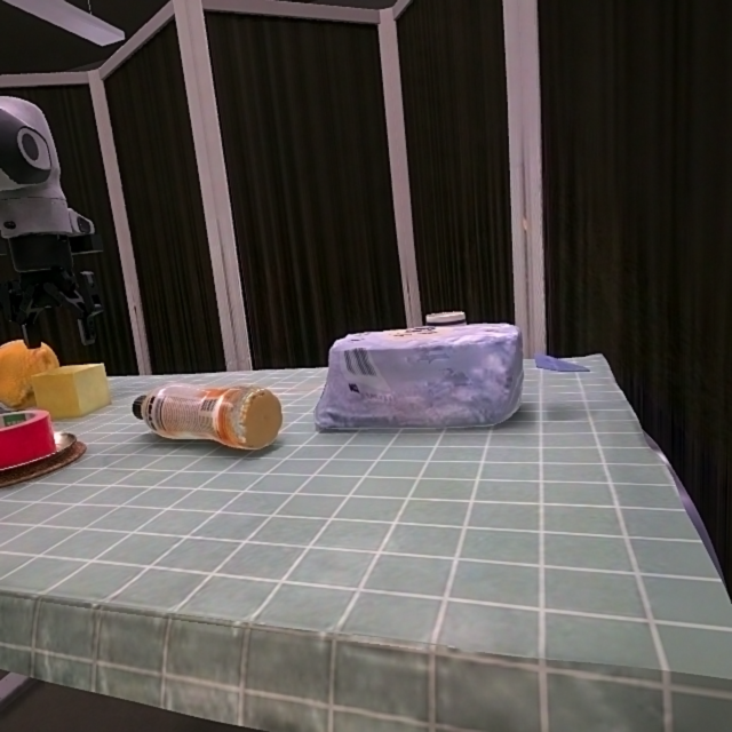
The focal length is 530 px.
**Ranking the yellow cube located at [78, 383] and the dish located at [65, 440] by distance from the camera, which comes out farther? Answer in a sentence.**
Given the yellow cube located at [78, 383] and the dish located at [65, 440], the farther one from the lens is the yellow cube.

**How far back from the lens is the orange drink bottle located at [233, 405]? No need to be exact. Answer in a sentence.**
The orange drink bottle located at [233, 405] appears at a camera distance of 52 cm.

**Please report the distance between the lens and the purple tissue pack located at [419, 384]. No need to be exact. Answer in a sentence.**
The depth of the purple tissue pack located at [419, 384] is 56 cm.

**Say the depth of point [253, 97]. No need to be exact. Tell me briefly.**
The depth at point [253, 97] is 119 cm.

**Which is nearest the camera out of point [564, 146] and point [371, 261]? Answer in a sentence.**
For point [564, 146] versus point [371, 261], closer to the camera is point [564, 146].

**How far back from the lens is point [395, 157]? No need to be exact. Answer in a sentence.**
From where the picture was taken, point [395, 157] is about 132 cm away.

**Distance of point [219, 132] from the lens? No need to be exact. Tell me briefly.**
The camera is separated from point [219, 132] by 116 cm.

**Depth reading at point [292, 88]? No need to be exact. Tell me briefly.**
Point [292, 88] is at a depth of 122 cm.

